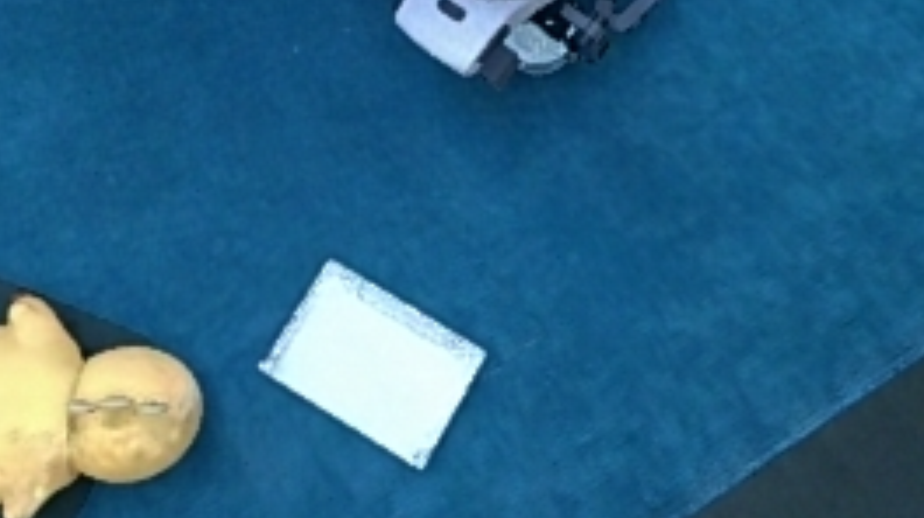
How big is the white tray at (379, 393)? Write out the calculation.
Physical size ≈ 14.4 cm
Edge pixels: (294, 312), (454, 411)
Size in the image = √((454 − 294)² + (411 − 312)²) = 188 px
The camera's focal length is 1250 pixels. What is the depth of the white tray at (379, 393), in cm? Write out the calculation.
Distance = focal length × physical size ÷ size in the image = 1250 × 14.4 ÷ 188 = 95.7 cm
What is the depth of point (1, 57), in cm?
105.4
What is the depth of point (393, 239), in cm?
98.7
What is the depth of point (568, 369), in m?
0.94
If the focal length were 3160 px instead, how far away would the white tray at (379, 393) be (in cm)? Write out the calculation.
Distance = focal length × physical size ÷ size in the image = 3160 × 14.4 ÷ 188 = 242.0 cm
